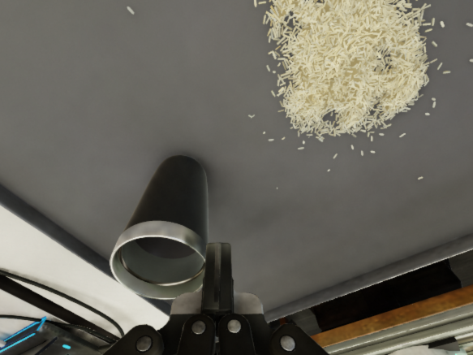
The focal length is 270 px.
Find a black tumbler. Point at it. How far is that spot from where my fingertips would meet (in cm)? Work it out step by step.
Where the fingertips would meet: at (218, 260), depth ≈ 13.9 cm
Black tumbler: at (165, 270), depth ≈ 24.0 cm
Ahead = object depth − fingertip depth = 24.0 − 13.9 = 10.1 cm
Right of the fingertips ≈ -5.0 cm
Down from the fingertips ≈ 3.2 cm
Distance = √(ahead² + right² + down²) = √(10.1² + (-5.0)² + 3.2²) = 11.7 cm
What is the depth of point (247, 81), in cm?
25.5
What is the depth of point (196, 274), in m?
0.22
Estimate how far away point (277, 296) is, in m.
0.46
